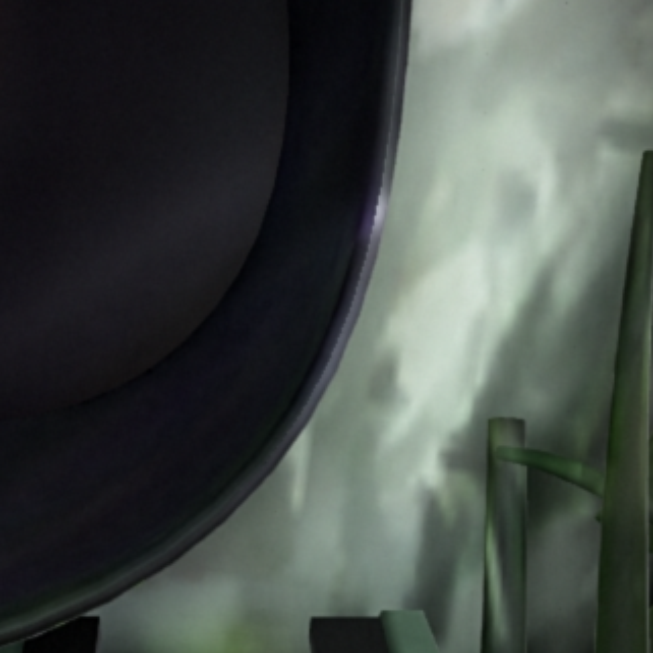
Now determine: point 605,121 or point 33,196, which is farther from the camera?
Answer: point 605,121
What's the depth to point 304,375 in cm? No need to be exact. Number only.
Answer: 9
Would point 458,310 be more than 30 centimetres from the camera in this shot?
Answer: nope
How far is point 582,90 to point 33,196 in cm? No need to be exact. Number only.
Answer: 7
